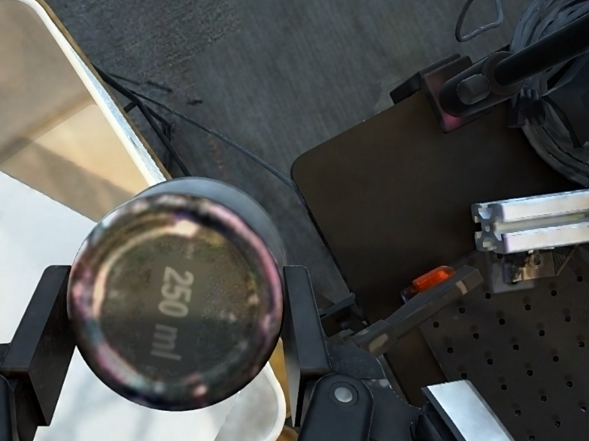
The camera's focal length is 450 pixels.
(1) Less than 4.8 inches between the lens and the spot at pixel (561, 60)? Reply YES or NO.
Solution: NO
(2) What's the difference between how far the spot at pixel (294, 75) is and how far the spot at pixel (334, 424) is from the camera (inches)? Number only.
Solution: 41.8
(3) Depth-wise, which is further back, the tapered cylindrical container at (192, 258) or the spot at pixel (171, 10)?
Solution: spot at pixel (171, 10)
